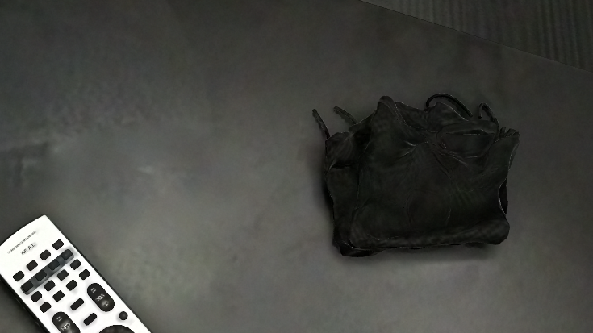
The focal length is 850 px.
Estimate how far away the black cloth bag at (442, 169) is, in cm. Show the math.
Real size: about 12.6 cm
Edges: (325, 180), (511, 163)
Apparent size = sqrt((511 - 325)^2 + (180 - 163)^2) = 187 px
Depth = focal length * real size / apparent size = 850 * 12.6 / 187 = 57.3 cm
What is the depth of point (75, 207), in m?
0.58
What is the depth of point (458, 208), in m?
0.57
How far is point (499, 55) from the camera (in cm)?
66.0
